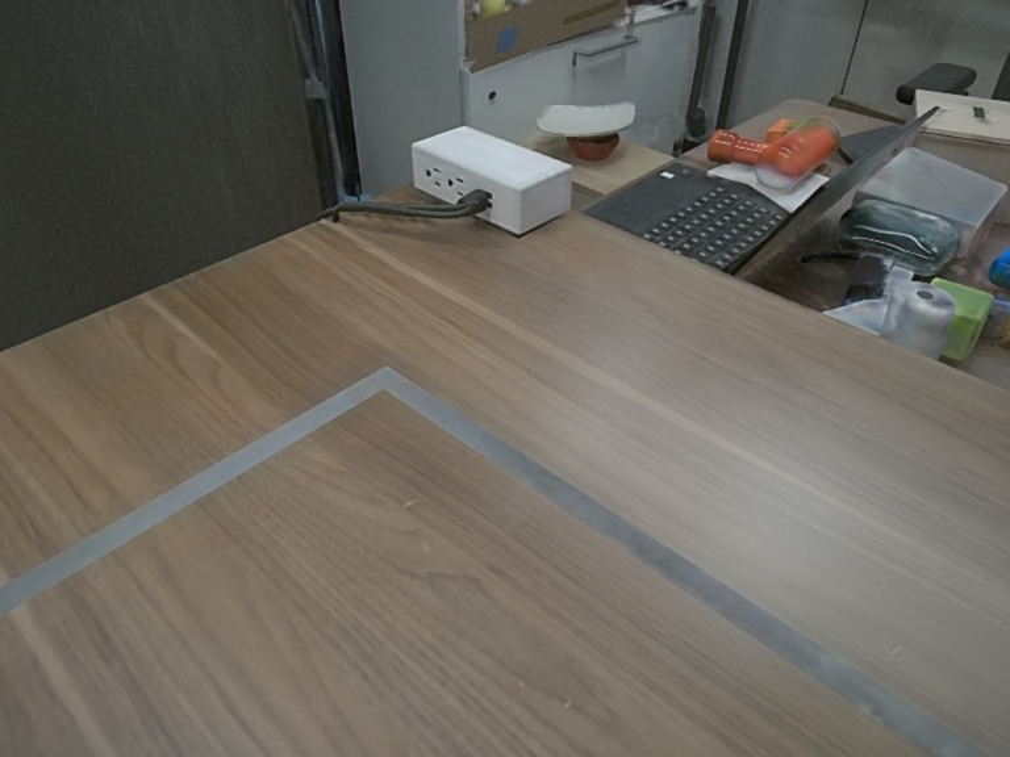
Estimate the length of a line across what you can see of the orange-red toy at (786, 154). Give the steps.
True size ≈ 14.7 cm
Edge pixels: (724, 164), (837, 147)
Size in the image = √((837 - 724)² + (164 - 147)²) = 114 px
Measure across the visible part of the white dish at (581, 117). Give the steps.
True size ≈ 17.7 cm
Edge pixels: (536, 123), (633, 117)
Size in the image = √((633 - 536)² + (123 - 117)²) = 97 px
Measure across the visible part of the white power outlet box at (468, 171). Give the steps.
True size ≈ 15.7 cm
Edge pixels: (411, 150), (569, 209)
Size in the image = √((569 - 411)² + (209 - 150)²) = 169 px
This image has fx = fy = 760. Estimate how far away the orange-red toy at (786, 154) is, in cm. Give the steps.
Depth = focal length · true size / size in the image = 760 · 14.7 / 114 = 98.0 cm
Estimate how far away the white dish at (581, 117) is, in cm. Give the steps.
Depth = focal length · true size / size in the image = 760 · 17.7 / 97 = 138.7 cm
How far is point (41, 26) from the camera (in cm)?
143.1
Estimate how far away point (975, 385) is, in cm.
50.6
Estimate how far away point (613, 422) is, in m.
0.478
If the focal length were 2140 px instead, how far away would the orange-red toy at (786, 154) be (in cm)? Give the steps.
Depth = focal length · true size / size in the image = 2140 · 14.7 / 114 = 275.9 cm
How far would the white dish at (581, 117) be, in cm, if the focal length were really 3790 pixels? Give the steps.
Depth = focal length · true size / size in the image = 3790 · 17.7 / 97 = 691.6 cm
